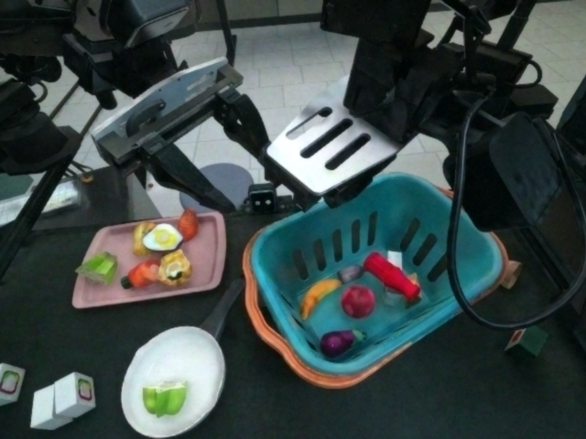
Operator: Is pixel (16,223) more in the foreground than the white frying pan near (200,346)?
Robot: No.
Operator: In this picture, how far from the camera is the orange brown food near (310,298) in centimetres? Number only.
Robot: 40.9
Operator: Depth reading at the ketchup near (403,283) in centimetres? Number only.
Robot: 36.3
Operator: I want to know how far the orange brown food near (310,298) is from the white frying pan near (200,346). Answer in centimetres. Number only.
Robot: 15.8
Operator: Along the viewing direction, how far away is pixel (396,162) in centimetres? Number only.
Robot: 170.7
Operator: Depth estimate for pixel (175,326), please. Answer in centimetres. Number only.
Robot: 42.4
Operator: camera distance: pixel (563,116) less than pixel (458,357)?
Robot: No.
